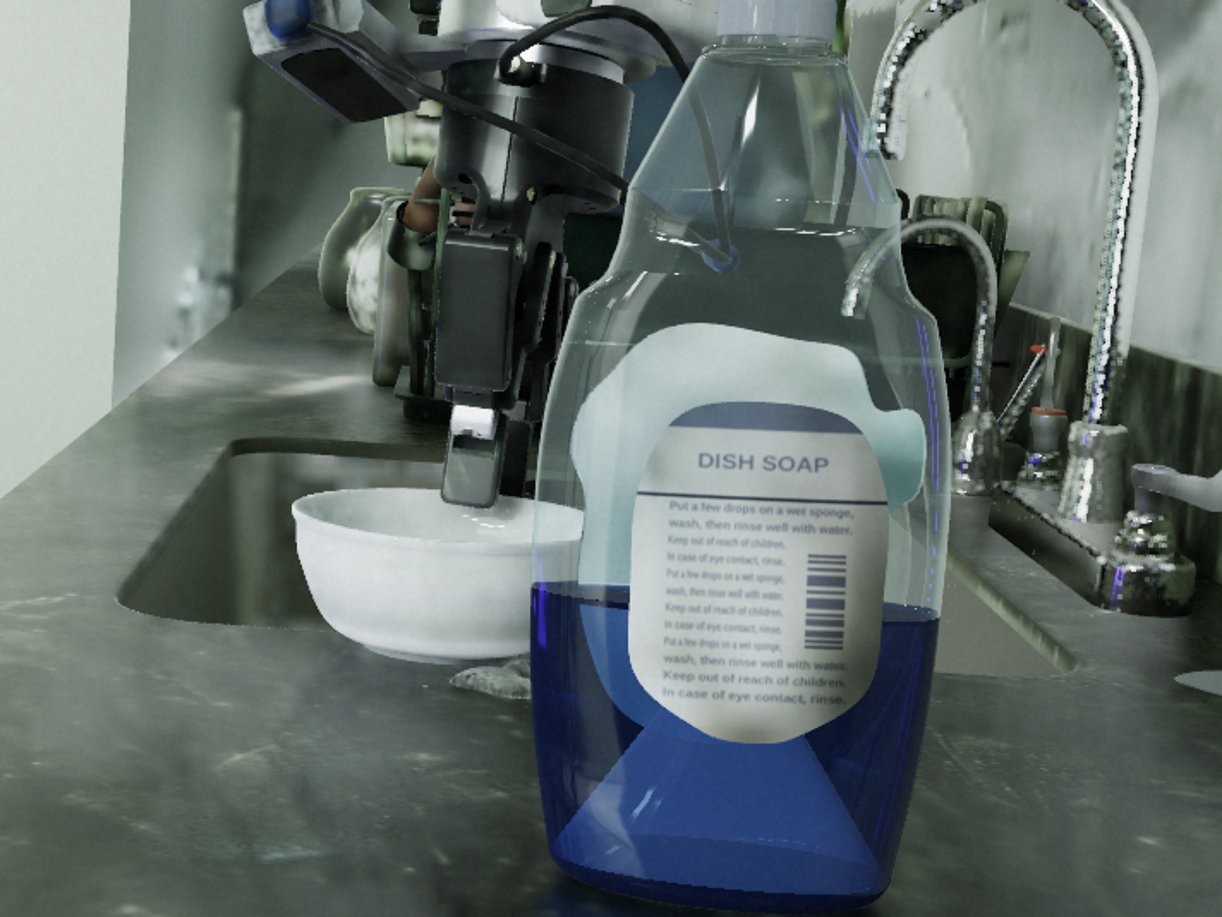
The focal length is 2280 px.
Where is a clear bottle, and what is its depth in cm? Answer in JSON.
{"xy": [661, 649], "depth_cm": 57.7}
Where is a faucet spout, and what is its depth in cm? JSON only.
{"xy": [1130, 182], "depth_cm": 111.2}
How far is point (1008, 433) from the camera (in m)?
1.376
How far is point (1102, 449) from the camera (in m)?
1.128
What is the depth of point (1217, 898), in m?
0.627
